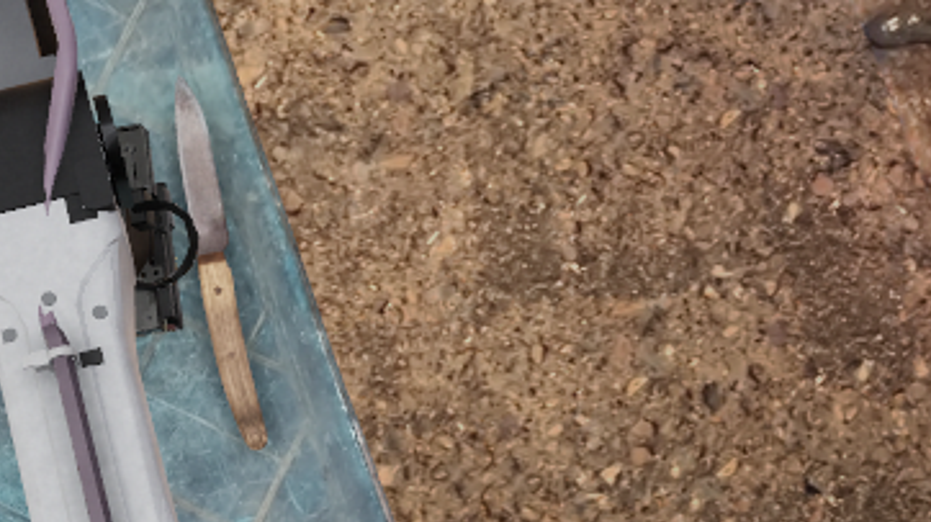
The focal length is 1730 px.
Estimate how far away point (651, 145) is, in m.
1.75
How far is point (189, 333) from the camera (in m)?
0.95
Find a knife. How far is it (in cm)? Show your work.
Position in the image: (214, 286)
Endpoints: (179, 75), (251, 449)
Size in the image = √((251 − 179)² + (449 − 75)²) = 381 px
Physical size ≈ 20.6 cm
Depth = focal length × physical size / size in the image = 1730 × 20.6 / 381 = 93.5 cm
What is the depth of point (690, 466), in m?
1.72
